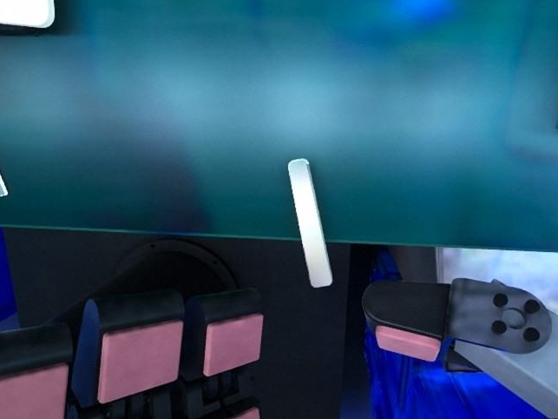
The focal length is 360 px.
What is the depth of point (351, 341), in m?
1.028
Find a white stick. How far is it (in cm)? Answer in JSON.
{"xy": [305, 203], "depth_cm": 17.6}
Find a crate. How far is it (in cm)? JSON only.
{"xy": [397, 390], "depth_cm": 58.2}
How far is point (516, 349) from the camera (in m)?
0.099
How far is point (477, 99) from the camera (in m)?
0.166
